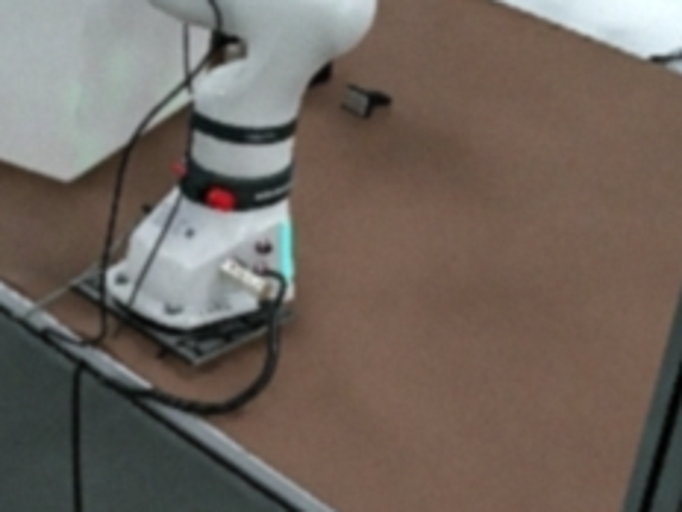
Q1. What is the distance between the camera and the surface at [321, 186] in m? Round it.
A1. about 2.2 meters

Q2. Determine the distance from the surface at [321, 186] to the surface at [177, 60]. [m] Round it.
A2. about 0.3 meters

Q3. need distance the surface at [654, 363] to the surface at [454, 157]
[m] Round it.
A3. about 0.5 meters

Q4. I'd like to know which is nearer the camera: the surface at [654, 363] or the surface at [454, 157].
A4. the surface at [654, 363]

